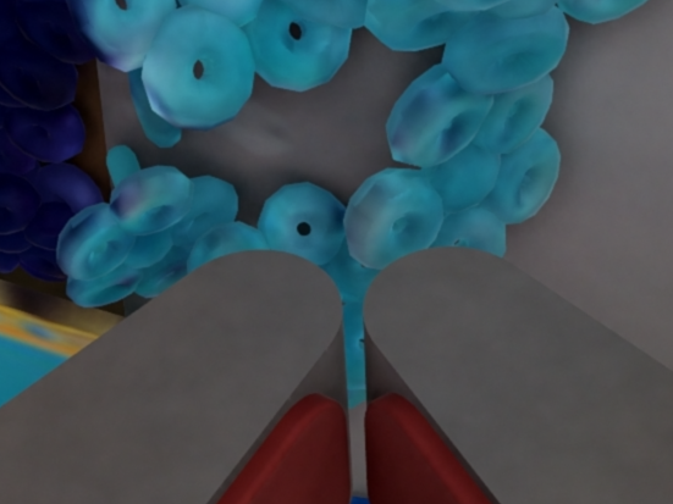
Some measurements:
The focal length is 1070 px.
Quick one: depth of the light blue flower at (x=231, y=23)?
0.130 meters
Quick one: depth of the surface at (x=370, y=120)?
0.164 meters
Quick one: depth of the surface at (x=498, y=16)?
0.117 meters
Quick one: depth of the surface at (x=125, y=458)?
0.101 meters
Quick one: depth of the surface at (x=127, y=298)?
0.227 meters
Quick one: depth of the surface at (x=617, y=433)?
0.101 meters
